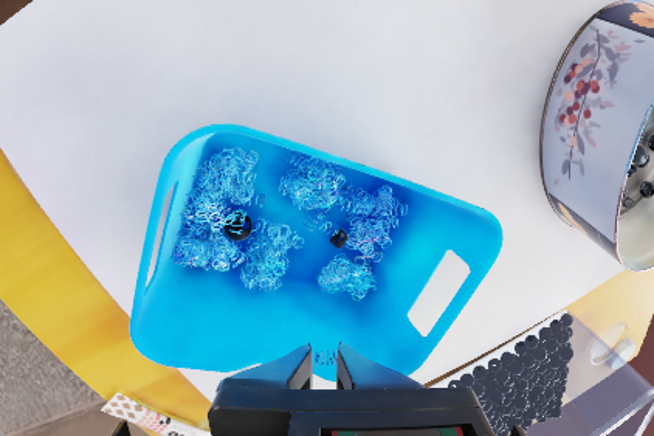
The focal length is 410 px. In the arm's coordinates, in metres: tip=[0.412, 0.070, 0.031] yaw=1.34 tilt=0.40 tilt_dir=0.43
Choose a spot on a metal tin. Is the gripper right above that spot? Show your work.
Metal tin: pixel (619, 75)
Spot straight below the gripper: (291, 260)
Gap right in the picture ≈ 0.174 m
Gap up in the picture ≈ 0.123 m
Picture right, in the arm's axes = (cos(yaw), sin(yaw)) = (cos(1.34), sin(1.34)) = (0.229, 0.973)
Picture up, in the arm's axes = (-sin(yaw), cos(yaw)) = (-0.973, 0.229)
Move = gap right × picture right + gap up × picture up = 0.174 × (0.229, 0.973) + 0.123 × (-0.973, 0.229) = (-0.080, 0.197) m
Goal = tip + move = (0.412, 0.070) + (-0.080, 0.197) = (0.332, 0.267) m
Distance to move = √((-0.080)² + 0.197²) = 0.213 m
Lined up (within 0.02 m)? 0.213 ≥ 0.02, so no
